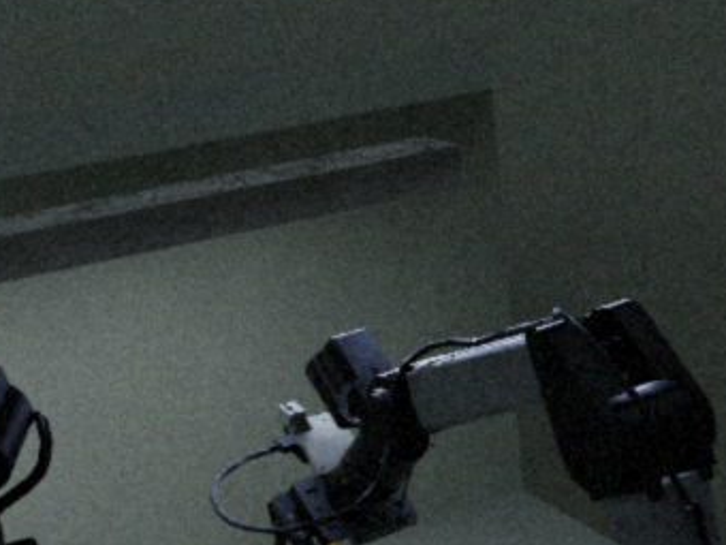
Quick one: pixel (184, 447) nearer the lens than pixel (558, 477)? Answer yes or no.
yes
Work out how far pixel (517, 184) is from the camera's viewpoint. Use m.
The camera is 2.35 m from pixel (517, 184).
distance pixel (287, 22) and pixel (558, 477)
Use m.
About 0.80 m apart.
